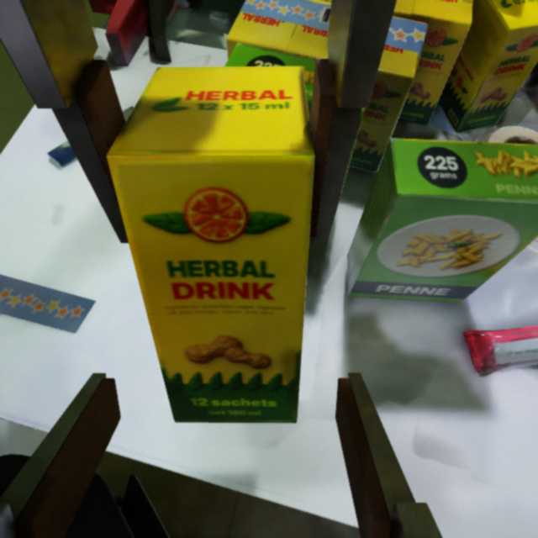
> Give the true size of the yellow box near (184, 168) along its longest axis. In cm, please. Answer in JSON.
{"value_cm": 12.9}
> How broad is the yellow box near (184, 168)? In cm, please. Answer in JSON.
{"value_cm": 4.7}
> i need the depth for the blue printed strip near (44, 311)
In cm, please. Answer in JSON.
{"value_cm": 34.4}
